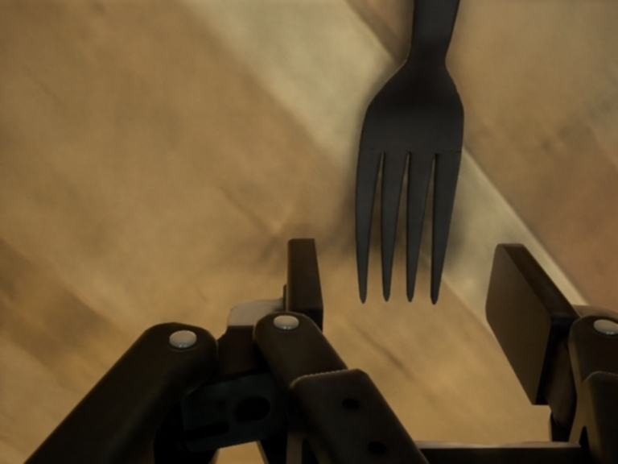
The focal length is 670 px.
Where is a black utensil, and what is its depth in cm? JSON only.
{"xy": [415, 115], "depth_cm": 15.7}
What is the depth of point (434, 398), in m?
0.208
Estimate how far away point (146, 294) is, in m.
0.184
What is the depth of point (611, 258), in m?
0.183
